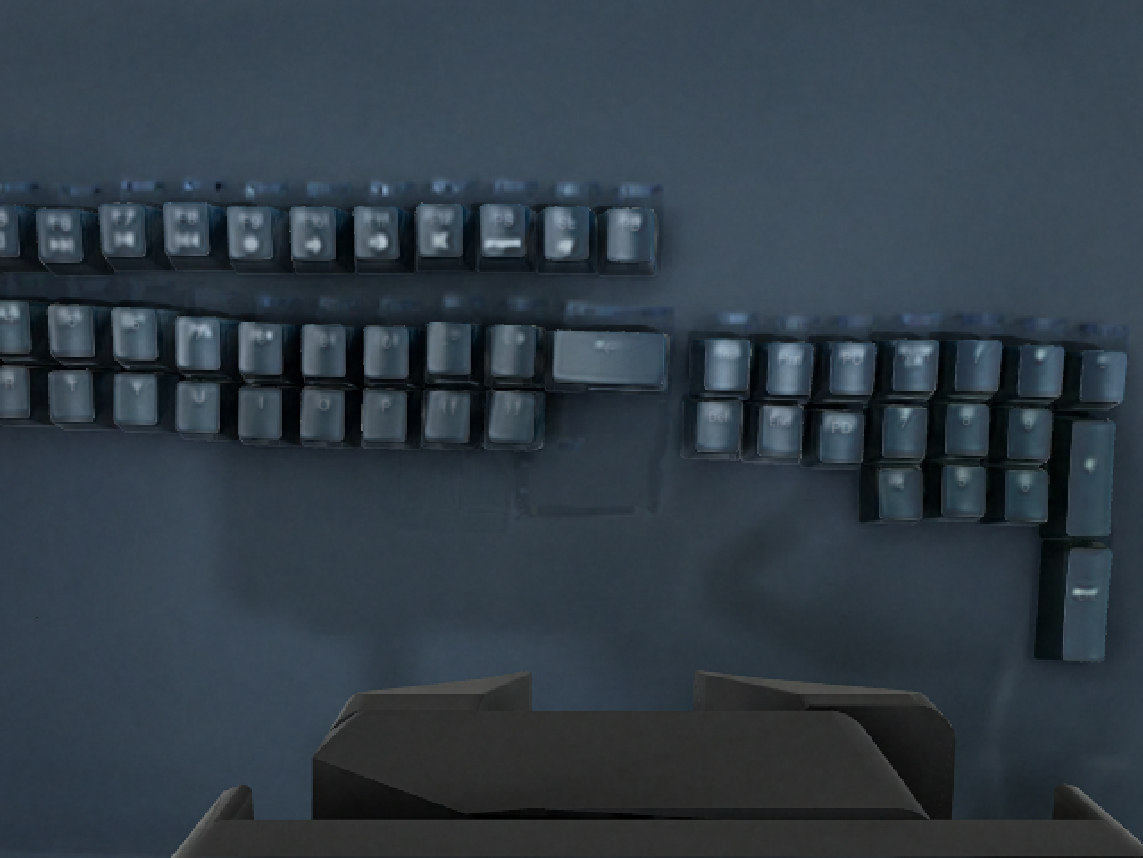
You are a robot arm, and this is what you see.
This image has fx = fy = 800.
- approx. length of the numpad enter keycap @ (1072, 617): 4 cm
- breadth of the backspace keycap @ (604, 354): 2 cm
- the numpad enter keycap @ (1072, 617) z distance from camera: 23 cm
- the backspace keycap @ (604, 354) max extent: 4 cm
